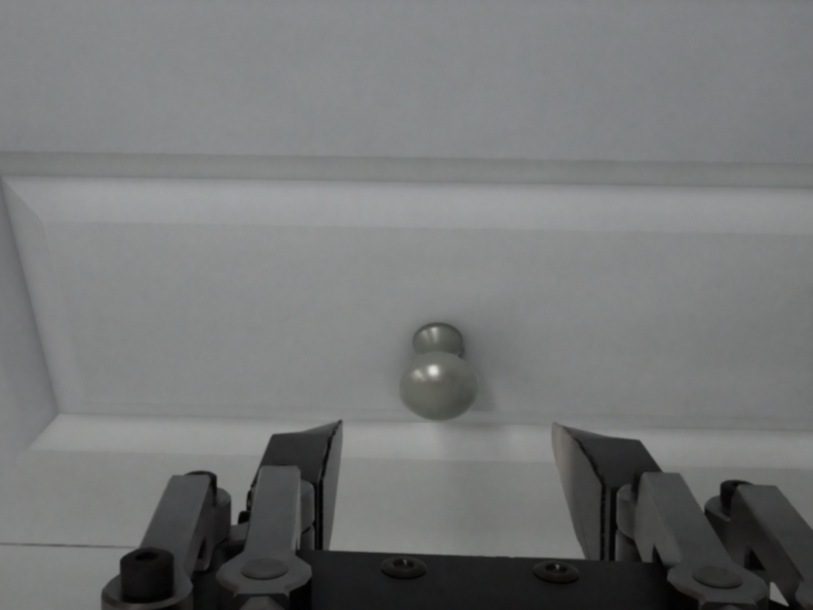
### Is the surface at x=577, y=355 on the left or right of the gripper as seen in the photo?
right

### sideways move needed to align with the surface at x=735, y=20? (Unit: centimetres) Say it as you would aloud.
right seven centimetres

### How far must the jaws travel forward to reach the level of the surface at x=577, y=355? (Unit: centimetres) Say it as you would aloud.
nine centimetres

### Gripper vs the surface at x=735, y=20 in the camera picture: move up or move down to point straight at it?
up

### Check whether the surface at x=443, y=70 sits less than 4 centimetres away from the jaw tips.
no

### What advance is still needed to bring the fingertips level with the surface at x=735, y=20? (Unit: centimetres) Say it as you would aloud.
three centimetres

